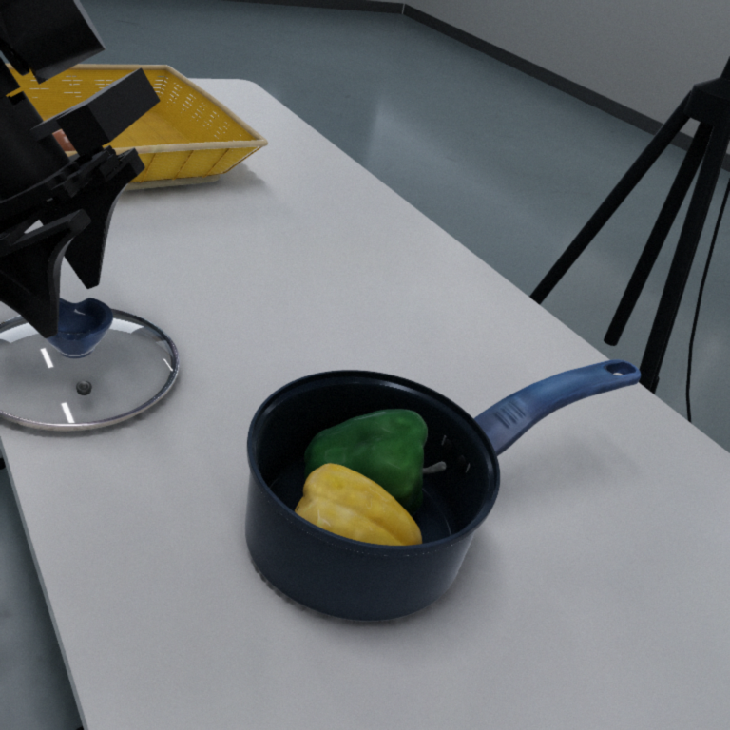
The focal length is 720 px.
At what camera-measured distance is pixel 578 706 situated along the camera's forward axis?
0.46 meters

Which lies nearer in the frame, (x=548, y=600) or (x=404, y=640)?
(x=404, y=640)

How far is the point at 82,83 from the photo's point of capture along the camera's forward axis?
1076 millimetres

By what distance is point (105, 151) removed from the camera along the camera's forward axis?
0.53 m

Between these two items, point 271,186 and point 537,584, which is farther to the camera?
point 271,186

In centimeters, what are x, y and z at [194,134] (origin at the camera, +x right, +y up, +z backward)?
(-25.1, 34.0, -106.4)

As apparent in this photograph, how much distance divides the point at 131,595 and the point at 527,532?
0.973 feet

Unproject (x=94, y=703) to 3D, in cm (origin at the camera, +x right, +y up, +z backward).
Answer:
(-15.1, -19.0, -40.4)

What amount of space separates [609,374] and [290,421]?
262mm

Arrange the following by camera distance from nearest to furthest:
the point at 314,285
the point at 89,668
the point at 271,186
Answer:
the point at 89,668
the point at 314,285
the point at 271,186

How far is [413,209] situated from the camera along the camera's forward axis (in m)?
1.04

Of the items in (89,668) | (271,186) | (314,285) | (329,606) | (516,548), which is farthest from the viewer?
(271,186)

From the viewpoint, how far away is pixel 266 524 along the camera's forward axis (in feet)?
1.51

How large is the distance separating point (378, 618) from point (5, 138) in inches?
15.92

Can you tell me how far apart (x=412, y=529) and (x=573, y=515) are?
18.0 centimetres

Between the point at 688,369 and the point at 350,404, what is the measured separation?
0.75 meters

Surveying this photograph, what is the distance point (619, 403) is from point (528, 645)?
1.074 ft

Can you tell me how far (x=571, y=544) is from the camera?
1.857 feet

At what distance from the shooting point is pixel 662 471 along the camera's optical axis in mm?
658

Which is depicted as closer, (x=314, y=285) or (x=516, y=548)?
(x=516, y=548)

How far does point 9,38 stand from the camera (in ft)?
1.51

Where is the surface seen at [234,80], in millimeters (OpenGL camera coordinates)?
(-252, 549, -1393)

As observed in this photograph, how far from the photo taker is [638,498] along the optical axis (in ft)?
2.04
